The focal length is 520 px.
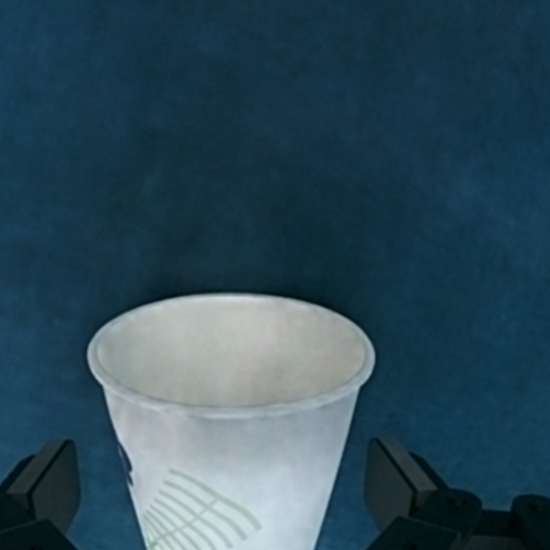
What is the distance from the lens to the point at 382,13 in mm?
153

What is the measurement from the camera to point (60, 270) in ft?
0.523

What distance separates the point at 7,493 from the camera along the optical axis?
0.094 meters

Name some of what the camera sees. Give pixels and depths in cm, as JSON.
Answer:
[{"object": "paper cup", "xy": [228, 388], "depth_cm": 17.0}]

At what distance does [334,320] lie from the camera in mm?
150

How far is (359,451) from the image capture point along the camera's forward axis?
18.3cm

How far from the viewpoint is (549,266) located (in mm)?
175

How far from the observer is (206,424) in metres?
0.102

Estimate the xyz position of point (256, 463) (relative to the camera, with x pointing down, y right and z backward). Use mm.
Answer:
(41, -4, -107)

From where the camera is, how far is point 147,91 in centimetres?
15.2

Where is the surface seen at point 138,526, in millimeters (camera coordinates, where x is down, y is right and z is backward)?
(98, -53, -181)

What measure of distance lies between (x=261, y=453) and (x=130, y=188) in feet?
0.306

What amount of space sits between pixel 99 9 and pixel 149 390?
0.124m

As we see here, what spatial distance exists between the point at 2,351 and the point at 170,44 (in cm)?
11.8

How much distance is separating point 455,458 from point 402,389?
41 millimetres
